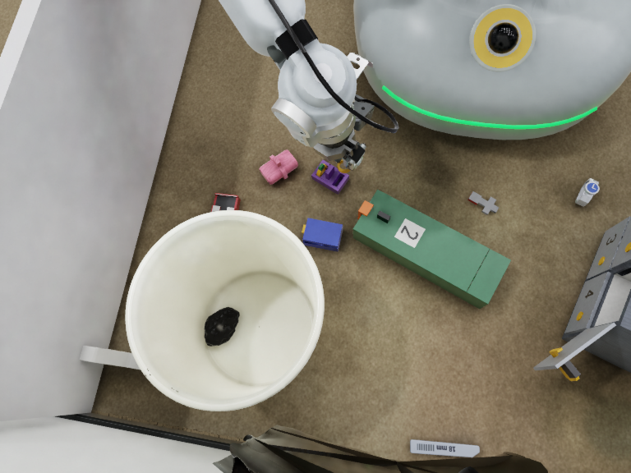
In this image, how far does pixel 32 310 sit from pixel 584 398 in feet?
2.827

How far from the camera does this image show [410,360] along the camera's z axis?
2.759 ft

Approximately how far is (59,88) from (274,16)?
337 mm

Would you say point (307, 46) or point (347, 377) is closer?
point (307, 46)

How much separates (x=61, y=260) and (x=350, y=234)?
48.7cm

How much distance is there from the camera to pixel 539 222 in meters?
0.896

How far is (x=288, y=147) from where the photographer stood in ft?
3.216

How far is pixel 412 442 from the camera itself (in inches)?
31.34

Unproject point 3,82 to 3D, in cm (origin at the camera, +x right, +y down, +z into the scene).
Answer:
(-37.3, -18.4, 57.8)

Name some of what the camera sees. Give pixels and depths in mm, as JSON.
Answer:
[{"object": "white watch", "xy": [587, 195], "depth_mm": 868}, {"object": "pink block", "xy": [281, 168], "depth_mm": 929}, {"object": "long green box", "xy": [446, 245], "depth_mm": 838}, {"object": "blue case", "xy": [331, 237], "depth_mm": 883}, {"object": "white trash bin", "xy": [281, 277], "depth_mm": 897}, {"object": "ring holder", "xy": [332, 181], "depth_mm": 932}]

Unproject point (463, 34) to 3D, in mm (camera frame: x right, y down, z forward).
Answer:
(238, -323, 776)

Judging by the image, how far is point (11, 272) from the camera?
615 mm

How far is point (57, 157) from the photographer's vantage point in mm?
676

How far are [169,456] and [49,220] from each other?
0.365 m

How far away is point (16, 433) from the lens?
62.8cm

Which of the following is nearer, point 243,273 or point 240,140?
point 243,273

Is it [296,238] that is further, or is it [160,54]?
[160,54]

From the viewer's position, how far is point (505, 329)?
0.844 meters
